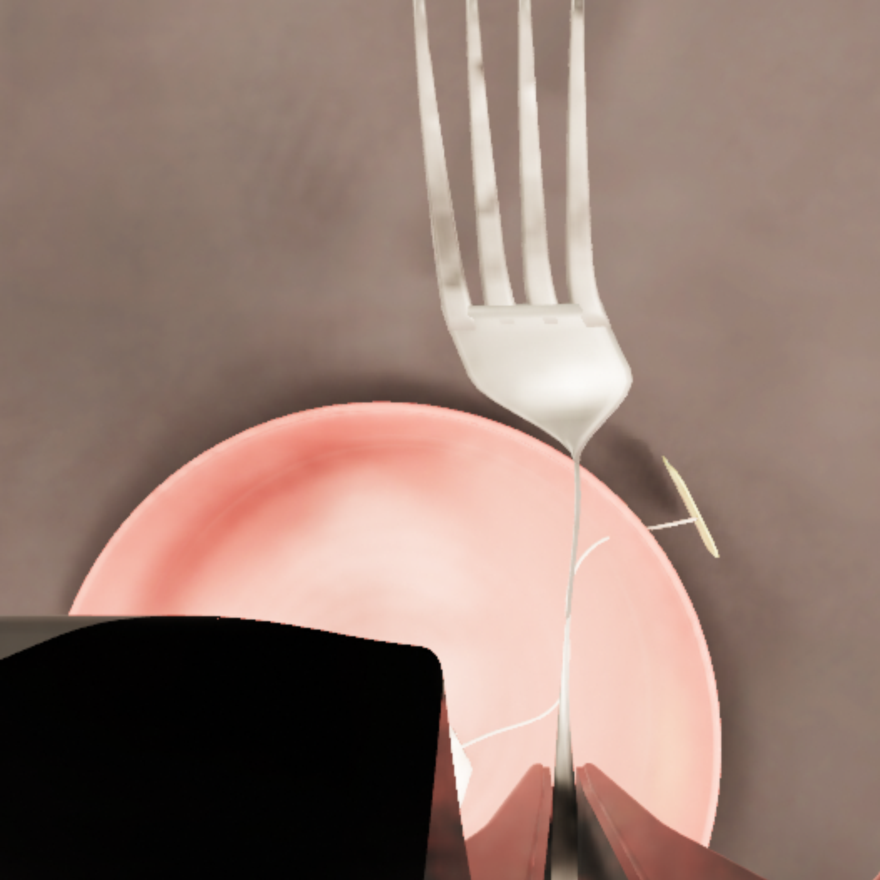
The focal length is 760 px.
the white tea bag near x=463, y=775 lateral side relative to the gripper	left
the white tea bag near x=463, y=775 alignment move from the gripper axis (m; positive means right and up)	(-0.024, -0.090)
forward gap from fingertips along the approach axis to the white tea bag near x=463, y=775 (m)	0.073
